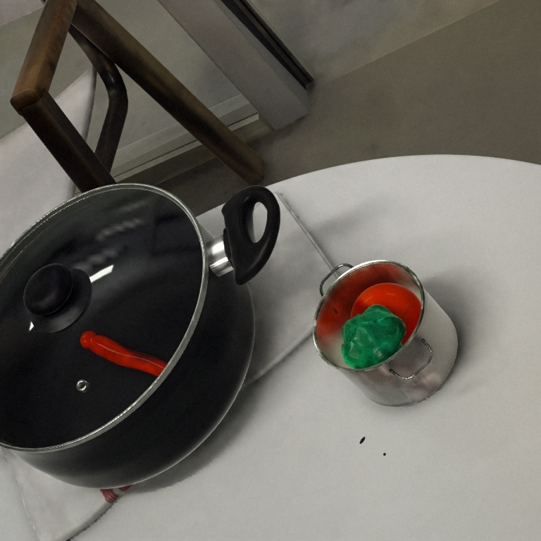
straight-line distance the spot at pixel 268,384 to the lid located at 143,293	14 cm
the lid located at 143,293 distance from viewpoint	128 cm
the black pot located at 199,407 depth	128 cm
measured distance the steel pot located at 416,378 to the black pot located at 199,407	17 cm
